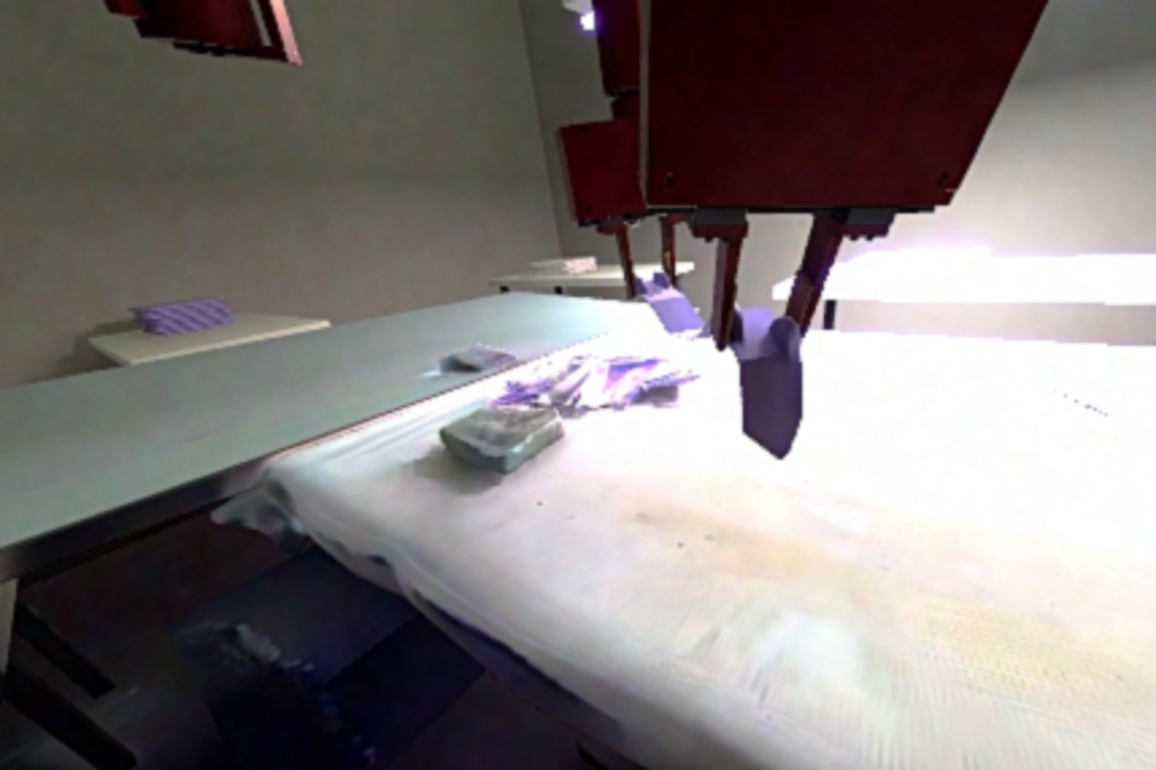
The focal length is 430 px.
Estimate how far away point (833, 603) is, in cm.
25.4
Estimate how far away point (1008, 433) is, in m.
0.408
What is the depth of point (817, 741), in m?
0.190
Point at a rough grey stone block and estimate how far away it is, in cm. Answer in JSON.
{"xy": [474, 439], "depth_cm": 45.0}
